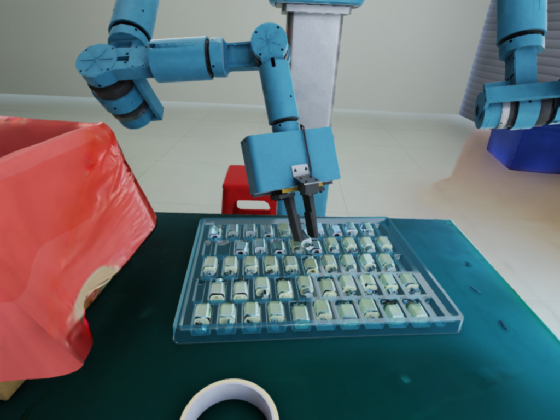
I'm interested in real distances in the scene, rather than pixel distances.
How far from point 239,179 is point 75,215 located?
3.961 ft

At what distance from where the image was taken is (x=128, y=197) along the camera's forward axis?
43.8 cm

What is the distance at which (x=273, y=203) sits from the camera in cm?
153.4

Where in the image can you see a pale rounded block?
(225, 311)

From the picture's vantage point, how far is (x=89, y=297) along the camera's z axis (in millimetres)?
439

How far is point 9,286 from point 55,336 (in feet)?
0.192

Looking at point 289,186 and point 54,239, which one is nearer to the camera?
point 54,239

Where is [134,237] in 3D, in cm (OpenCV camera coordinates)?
(-18.9, 3.5, 43.5)

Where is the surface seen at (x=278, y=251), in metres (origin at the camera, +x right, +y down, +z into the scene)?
(-0.003, 0.068, 0.540)

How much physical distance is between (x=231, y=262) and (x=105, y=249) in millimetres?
180

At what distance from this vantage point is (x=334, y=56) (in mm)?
775

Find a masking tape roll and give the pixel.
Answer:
(204, 395)

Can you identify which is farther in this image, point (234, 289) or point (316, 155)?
point (316, 155)

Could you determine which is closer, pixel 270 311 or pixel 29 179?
pixel 29 179

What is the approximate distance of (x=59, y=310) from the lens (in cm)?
31.0

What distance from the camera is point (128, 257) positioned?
414mm

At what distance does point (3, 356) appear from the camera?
26.0 centimetres

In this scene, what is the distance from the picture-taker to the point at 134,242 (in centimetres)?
43.2

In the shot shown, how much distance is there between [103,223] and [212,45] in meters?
0.332
